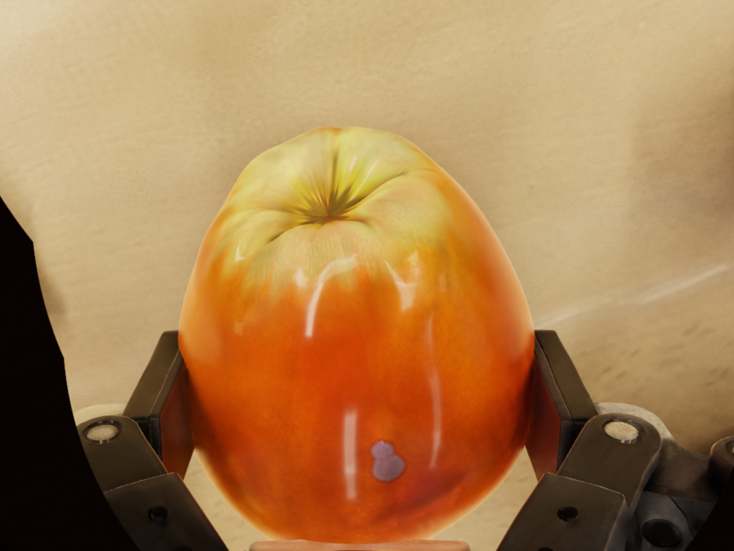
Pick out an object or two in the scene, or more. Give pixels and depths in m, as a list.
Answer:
- orange-red toy fruit (361,390): 0.138 m

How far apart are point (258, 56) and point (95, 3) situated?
0.135ft

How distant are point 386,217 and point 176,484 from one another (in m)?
0.053

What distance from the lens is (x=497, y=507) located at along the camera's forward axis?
0.253 metres

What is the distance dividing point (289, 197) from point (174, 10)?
0.079 meters

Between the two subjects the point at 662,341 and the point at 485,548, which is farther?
the point at 485,548

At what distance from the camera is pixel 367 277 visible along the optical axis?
13.3 cm

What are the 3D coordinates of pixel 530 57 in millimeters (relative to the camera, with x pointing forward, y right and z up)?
(206, 40, 53)

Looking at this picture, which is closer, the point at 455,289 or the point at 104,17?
the point at 455,289

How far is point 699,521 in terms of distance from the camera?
0.127 metres

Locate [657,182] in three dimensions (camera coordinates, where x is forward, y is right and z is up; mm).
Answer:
(217, 75, 24)

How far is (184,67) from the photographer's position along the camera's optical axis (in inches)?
8.15

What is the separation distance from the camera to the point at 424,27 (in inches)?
8.01

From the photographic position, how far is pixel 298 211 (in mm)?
151

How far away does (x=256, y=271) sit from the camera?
0.139 m

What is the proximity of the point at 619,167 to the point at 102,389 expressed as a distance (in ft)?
0.509

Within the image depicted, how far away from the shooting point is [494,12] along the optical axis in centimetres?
20.2

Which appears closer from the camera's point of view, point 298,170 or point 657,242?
point 298,170
